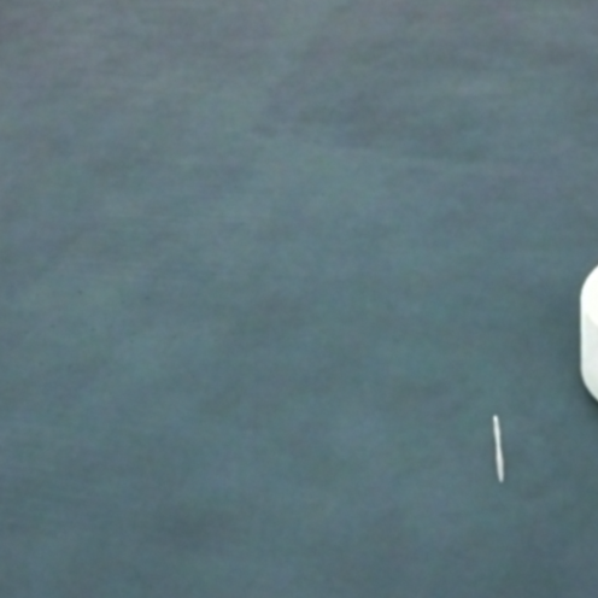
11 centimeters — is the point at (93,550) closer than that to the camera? nope
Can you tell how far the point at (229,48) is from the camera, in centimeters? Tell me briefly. Roughly 38.2 centimeters from the viewpoint.
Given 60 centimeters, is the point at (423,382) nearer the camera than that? yep
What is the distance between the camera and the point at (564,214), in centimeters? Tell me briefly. 30.0 centimeters, roughly.
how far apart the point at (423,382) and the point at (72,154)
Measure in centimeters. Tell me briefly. 11.3 centimeters or so.
